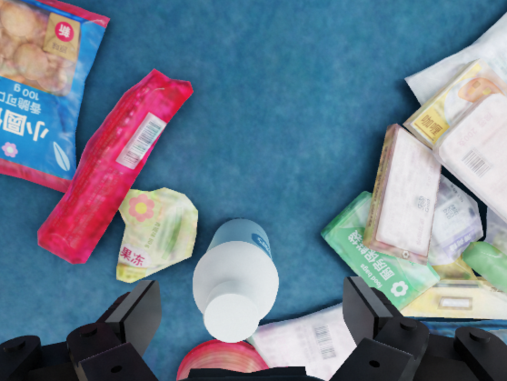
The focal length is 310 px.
Measure the red long snack packet seen at (111, 180) for me, longest side.
8.3 inches
